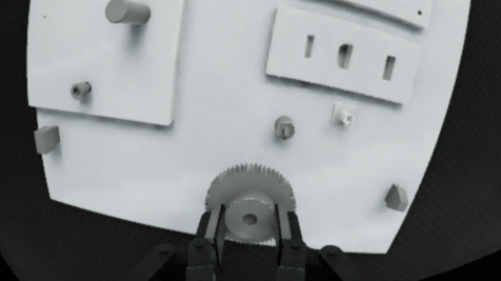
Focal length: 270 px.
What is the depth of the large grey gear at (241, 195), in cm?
17.3
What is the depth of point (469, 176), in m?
0.24
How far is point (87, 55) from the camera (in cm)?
17.3
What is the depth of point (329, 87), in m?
0.20
